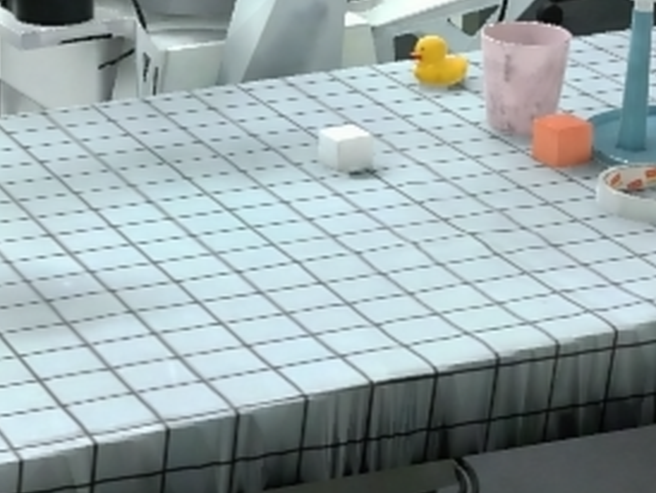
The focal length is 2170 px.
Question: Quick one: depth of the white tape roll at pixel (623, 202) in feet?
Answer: 5.4

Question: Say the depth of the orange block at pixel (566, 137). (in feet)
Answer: 5.7

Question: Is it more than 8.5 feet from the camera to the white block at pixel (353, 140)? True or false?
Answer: false

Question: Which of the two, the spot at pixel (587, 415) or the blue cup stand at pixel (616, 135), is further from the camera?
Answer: blue cup stand at pixel (616, 135)

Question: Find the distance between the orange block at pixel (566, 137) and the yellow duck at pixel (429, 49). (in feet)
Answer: 0.8

